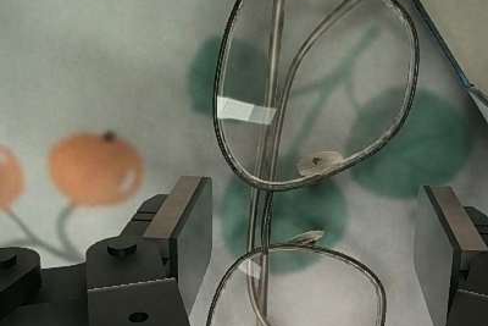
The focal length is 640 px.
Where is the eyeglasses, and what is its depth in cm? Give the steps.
Location: (282, 148)
Edge pixels: (214, 127), (380, 150)
Apparent size = sqrt((380 - 214)**2 + (150 - 127)**2) = 168 px
Real size ~ 4.2 cm
Distance from the camera = focal length * real size / apparent size = 640 * 4.2 / 168 = 16.0 cm
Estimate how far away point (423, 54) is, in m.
0.161
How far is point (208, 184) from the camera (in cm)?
14.9
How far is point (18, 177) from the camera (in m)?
0.169
